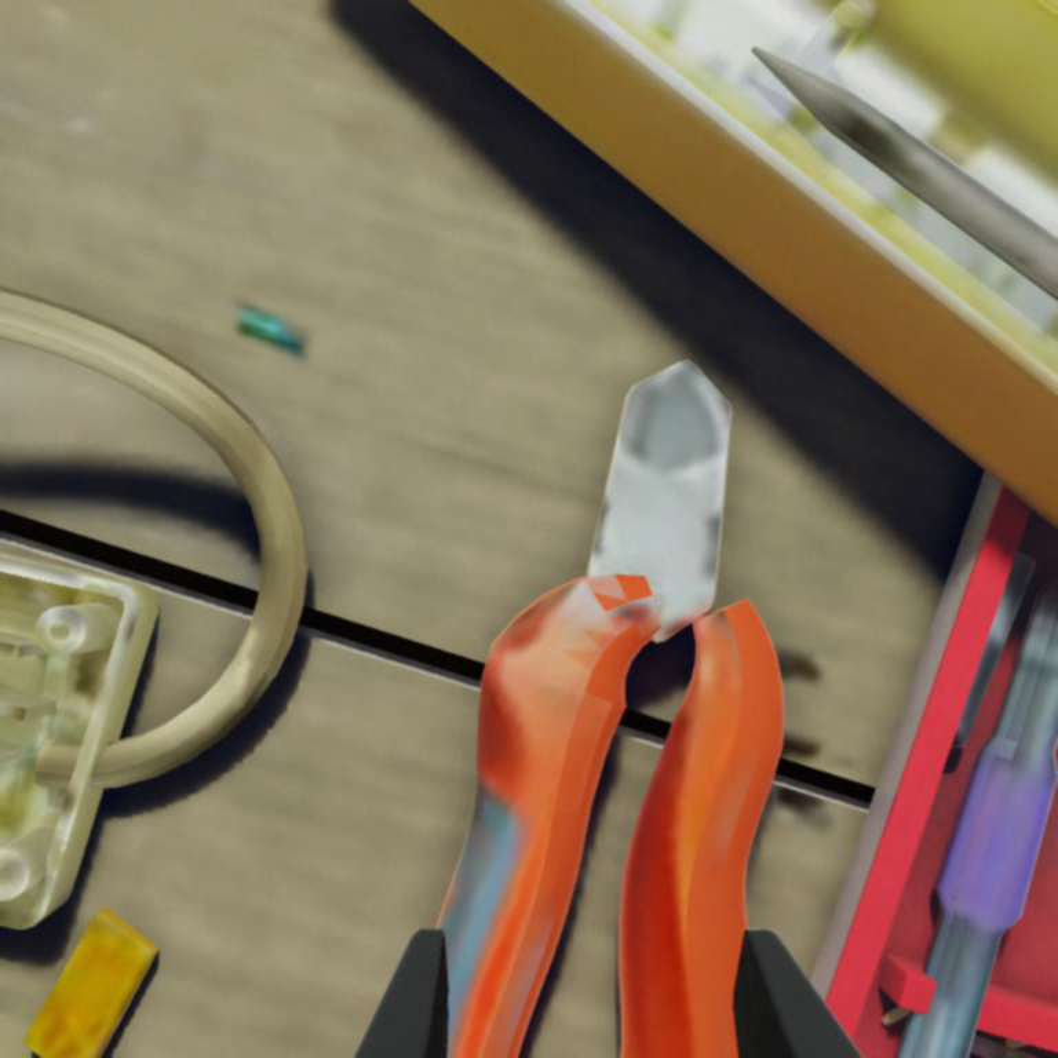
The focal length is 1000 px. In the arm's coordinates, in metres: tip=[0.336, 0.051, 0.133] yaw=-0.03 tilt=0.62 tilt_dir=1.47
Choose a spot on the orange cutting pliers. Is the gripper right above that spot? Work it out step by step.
Orange cutting pliers: at (672, 965)
Spot straight below the gripper: (559, 850)
Error right in the picture ≈ 0.018 m
Error up in the picture ≈ -0.017 m
Picture right, in the arm's axes = (cos(yaw), sin(yaw)) = (cos(-0.03), sin(-0.03)) = (1.000, -0.030)
Picture up, in the arm's axes = (-sin(yaw), cos(yaw)) = (0.030, 1.000)
Move = error right × picture right + error up × picture up = 0.018 × (1.000, -0.030) + (-0.017) × (0.030, 1.000) = (0.017, -0.018) m
New position = tip + move = (0.336, 0.051) + (0.017, -0.018) = (0.353, 0.033) m
Distance to move = √(0.017² + (-0.018)²) = 0.025 m
Lined up (within 0.02 m)? 0.025 ≥ 0.02, so no
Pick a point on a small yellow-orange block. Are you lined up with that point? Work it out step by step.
Small yellow-orange block: at (72, 1004)
Spot straight below the gripper: (559, 850)
Error right in the picture ≈ -0.082 m
Error up in the picture ≈ -0.029 m
Picture right, in the arm's axes = (cos(yaw), sin(yaw)) = (cos(-0.03), sin(-0.03)) = (1.000, -0.030)
Picture up, in the arm's axes = (-sin(yaw), cos(yaw)) = (0.030, 1.000)
Move = error right × picture right + error up × picture up = -0.082 × (1.000, -0.030) + (-0.029) × (0.030, 1.000) = (-0.083, -0.027) m
New position = tip + move = (0.336, 0.051) + (-0.083, -0.027) = (0.253, 0.024) m
Distance to move = √((-0.083)² + (-0.027)²) = 0.087 m
Lined up (within 0.02 m)? 0.087 ≥ 0.02, so no
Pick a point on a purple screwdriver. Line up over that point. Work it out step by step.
Purple screwdriver: at (974, 857)
Spot straight below the gripper: (559, 850)
Error right in the picture ≈ 0.071 m
Error up in the picture ≈ -0.004 m
Picture right, in the arm's axes = (cos(yaw), sin(yaw)) = (cos(-0.03), sin(-0.03)) = (1.000, -0.030)
Picture up, in the arm's axes = (-sin(yaw), cos(yaw)) = (0.030, 1.000)
Move = error right × picture right + error up × picture up = 0.071 × (1.000, -0.030) + (-0.004) × (0.030, 1.000) = (0.071, -0.006) m
New position = tip + move = (0.336, 0.051) + (0.071, -0.006) = (0.407, 0.045) m
Distance to move = √(0.071² + (-0.006)²) = 0.071 m
Lined up before the move (within 0.02 m)? 0.071 ≥ 0.02, so no
